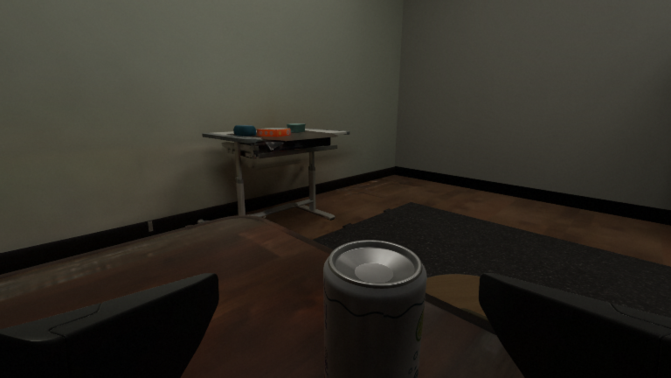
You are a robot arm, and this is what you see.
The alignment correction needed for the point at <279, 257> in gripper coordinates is 6.9 centimeters to the left and 7.1 centimeters down.
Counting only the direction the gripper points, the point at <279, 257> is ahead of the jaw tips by 23.4 centimeters.
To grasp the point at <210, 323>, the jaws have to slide left.
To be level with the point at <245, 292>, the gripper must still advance 16.8 centimeters.
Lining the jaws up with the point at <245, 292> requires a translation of 8.8 centimeters to the left and 8.1 centimeters down.
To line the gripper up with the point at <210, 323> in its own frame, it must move 8.7 centimeters down.
